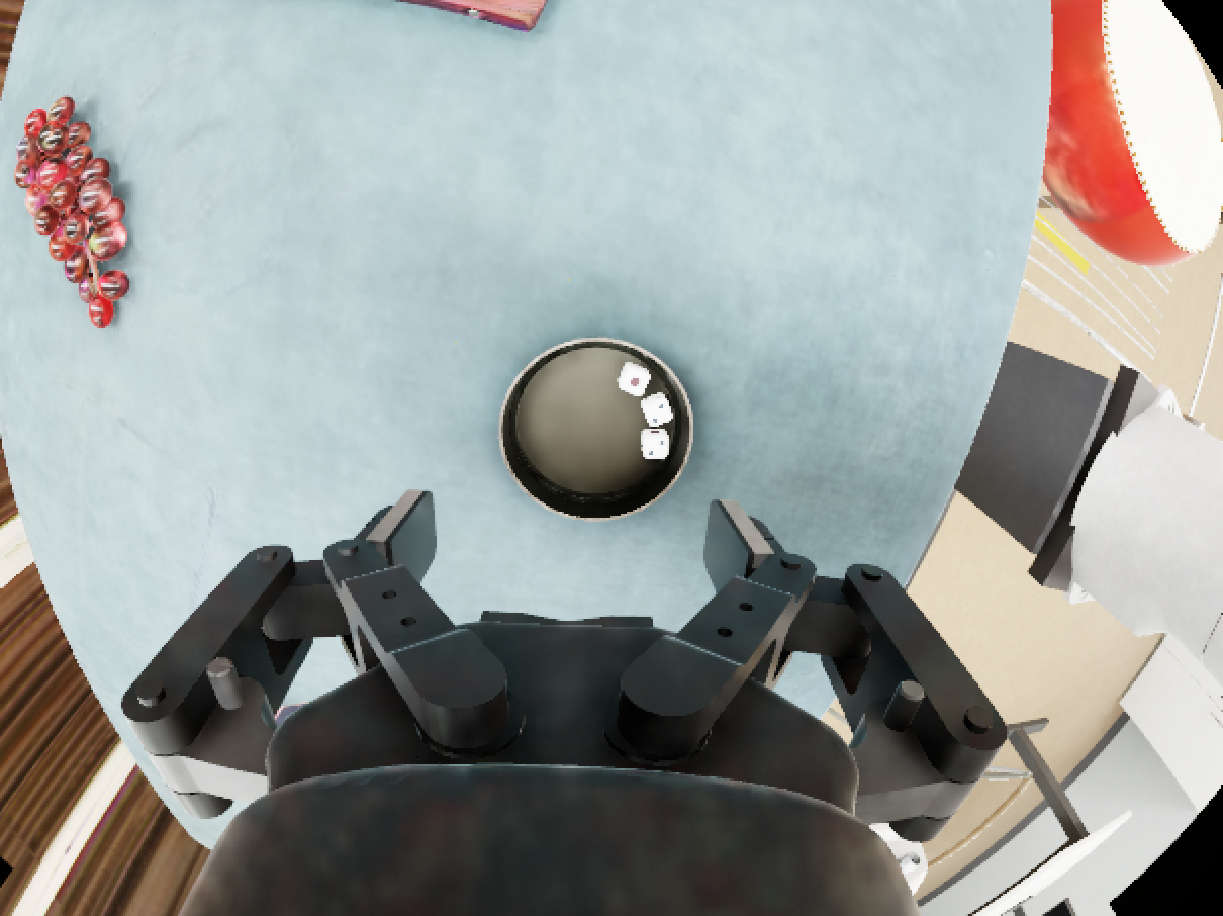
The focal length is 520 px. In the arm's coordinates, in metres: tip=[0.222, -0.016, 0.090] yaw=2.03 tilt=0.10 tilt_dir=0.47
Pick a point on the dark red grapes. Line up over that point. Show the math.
Dark red grapes: pixel (71, 170)
Spot straight below the gripper: (574, 429)
Gap right in the picture ≈ -0.280 m
Gap up in the picture ≈ 0.156 m
Picture right, in the arm's axes = (cos(yaw), sin(yaw)) = (cos(2.03), sin(2.03)) = (-0.443, 0.896)
Picture up, in the arm's axes = (-sin(yaw), cos(yaw)) = (-0.896, -0.443)
Move = gap right · picture right + gap up · picture up = -0.280 · (-0.443, 0.896) + 0.156 · (-0.896, -0.443) = (-0.016, -0.320) m
Goal = tip + move = (0.222, -0.016) + (-0.016, -0.320) = (0.206, -0.336) m
Length of the move = √((-0.016)² + (-0.320)²) = 0.320 m
Lined up to begin with (within 0.02 m)? 0.320 ≥ 0.02, so no
